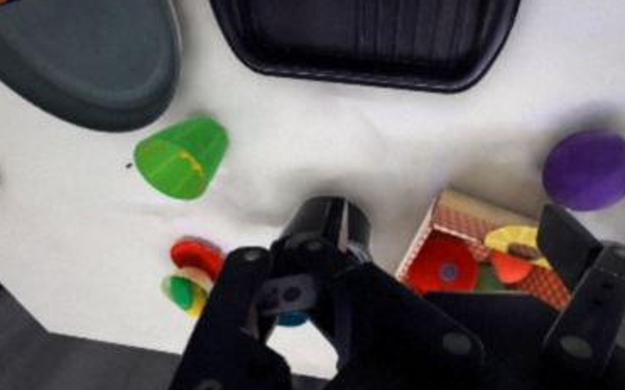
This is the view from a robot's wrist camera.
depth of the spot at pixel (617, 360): 7 centimetres
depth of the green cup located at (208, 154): 41 centimetres
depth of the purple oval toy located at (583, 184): 29 centimetres
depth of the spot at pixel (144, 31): 41 centimetres
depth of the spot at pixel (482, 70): 30 centimetres
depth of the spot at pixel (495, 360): 7 centimetres
